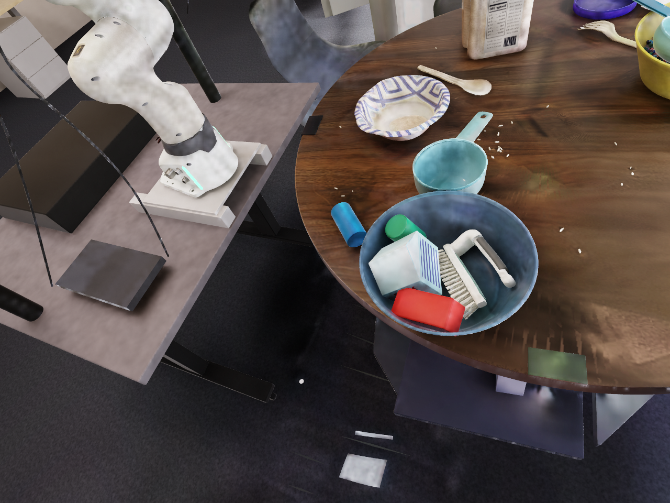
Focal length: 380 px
Looking through the camera, the teal measuring cup near (465,174) is about 516 mm away.
The white fork near (609,31) lies at roughly 611 mm from the camera.
distance from the blue cylinder block near (357,235) to the white box near (411,258) is roughly 120 mm
In this photo, of the blue cylinder block near (357,235) and pixel (288,391), the more distant one is pixel (288,391).
In the depth comparison of the patterned white bowl near (413,94) and the white brush near (457,288), the closer one is the white brush.
